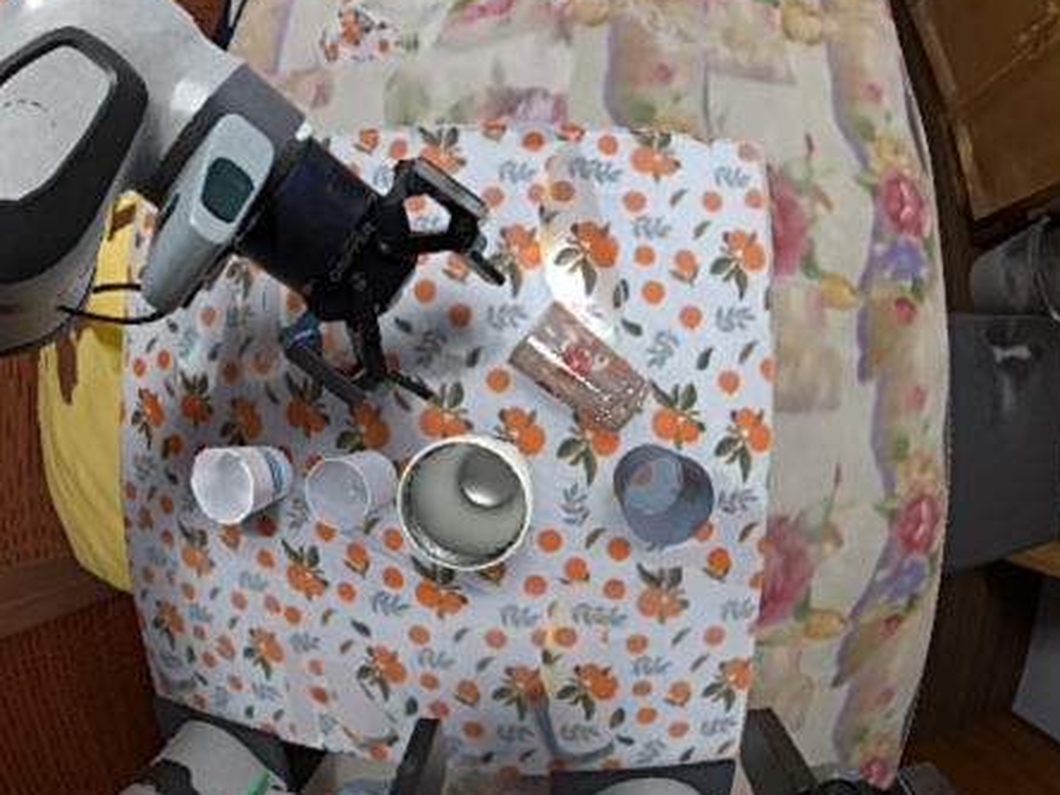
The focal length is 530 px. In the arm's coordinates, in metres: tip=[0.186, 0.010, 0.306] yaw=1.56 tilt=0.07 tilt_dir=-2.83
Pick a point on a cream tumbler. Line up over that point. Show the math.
Cream tumbler: at (466, 476)
Going straight down, the gripper lands at: (575, 504)
Error right in the image: about -0.095 m
Error up in the image: about 0.026 m
Image right, in the arm's axes = (cos(yaw), sin(yaw)) = (cos(1.56), sin(1.56)) = (0.011, 1.000)
Image up, in the arm's axes = (-sin(yaw), cos(yaw)) = (-1.000, 0.011)
Move = error right * image right + error up * image up = -0.095 * (0.011, 1.000) + 0.026 * (-1.000, 0.011) = (-0.027, -0.095) m
Goal = tip + move = (0.186, 0.010) + (-0.027, -0.095) = (0.159, -0.085) m
Length of the move = sqrt((-0.027)^2 + (-0.095)^2) = 0.099 m
Lined up before the move (within 0.02 m)? 0.099 >= 0.02, so no
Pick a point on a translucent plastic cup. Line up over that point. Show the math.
Translucent plastic cup: at (376, 485)
Going straight down, the gripper lands at: (575, 504)
Error right in the image: about -0.160 m
Error up in the image: about 0.023 m
Image right, in the arm's axes = (cos(yaw), sin(yaw)) = (cos(1.56), sin(1.56)) = (0.011, 1.000)
Image up, in the arm's axes = (-sin(yaw), cos(yaw)) = (-1.000, 0.011)
Move = error right * image right + error up * image up = -0.160 * (0.011, 1.000) + 0.023 * (-1.000, 0.011) = (-0.025, -0.160) m
Goal = tip + move = (0.186, 0.010) + (-0.025, -0.160) = (0.161, -0.150) m
Length of the move = sqrt((-0.025)^2 + (-0.160)^2) = 0.162 m
Lined up before the move (within 0.02 m)? 0.162 >= 0.02, so no
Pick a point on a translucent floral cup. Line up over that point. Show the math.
Translucent floral cup: at (552, 366)
Going straight down, the gripper lands at: (575, 504)
Error right in the image: about -0.019 m
Error up in the image: about 0.120 m
Image right, in the arm's axes = (cos(yaw), sin(yaw)) = (cos(1.56), sin(1.56)) = (0.011, 1.000)
Image up, in the arm's axes = (-sin(yaw), cos(yaw)) = (-1.000, 0.011)
Move = error right * image right + error up * image up = -0.019 * (0.011, 1.000) + 0.120 * (-1.000, 0.011) = (-0.120, -0.018) m
Goal = tip + move = (0.186, 0.010) + (-0.120, -0.018) = (0.066, -0.008) m
Length of the move = sqrt((-0.120)^2 + (-0.018)^2) = 0.121 m
Lined up before the move (within 0.02 m)? 0.121 >= 0.02, so no
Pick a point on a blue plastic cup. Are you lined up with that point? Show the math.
Blue plastic cup: at (669, 502)
Going straight down, the gripper lands at: (575, 504)
Error right in the image: about 0.083 m
Error up in the image: about 0.001 m
Image right, in the arm's axes = (cos(yaw), sin(yaw)) = (cos(1.56), sin(1.56)) = (0.011, 1.000)
Image up, in the arm's axes = (-sin(yaw), cos(yaw)) = (-1.000, 0.011)
Move = error right * image right + error up * image up = 0.083 * (0.011, 1.000) + 0.001 * (-1.000, 0.011) = (0.000, 0.083) m
Goal = tip + move = (0.186, 0.010) + (0.000, 0.083) = (0.186, 0.093) m
Length of the move = sqrt(0.000^2 + 0.083^2) = 0.083 m
Lined up (within 0.02 m)? 0.083 >= 0.02, so no
